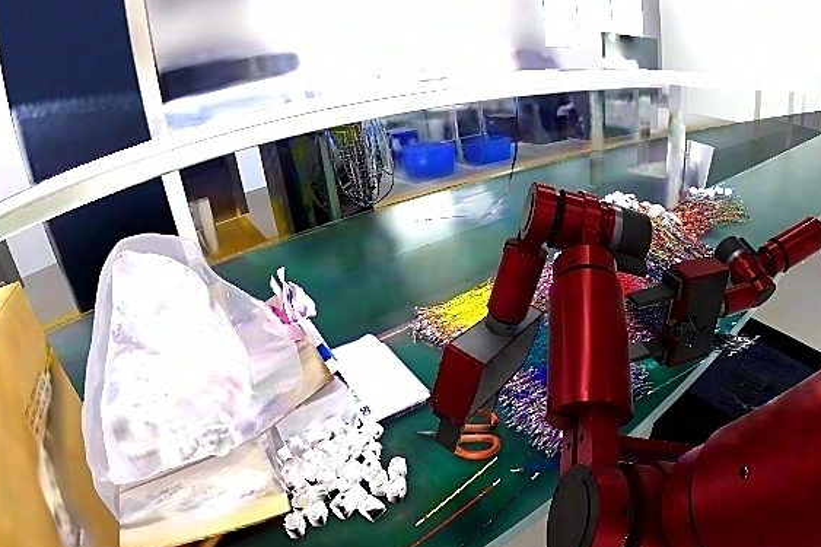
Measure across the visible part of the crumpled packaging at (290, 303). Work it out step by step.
Actual span: about 5.0 cm
Endpoints: (275, 316), (303, 292)
Span in the image = sqrt((303 - 275)^2 + (316 - 292)^2) = 37 px
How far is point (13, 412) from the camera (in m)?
0.345
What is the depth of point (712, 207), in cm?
123.9
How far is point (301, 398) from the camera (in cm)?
46.7
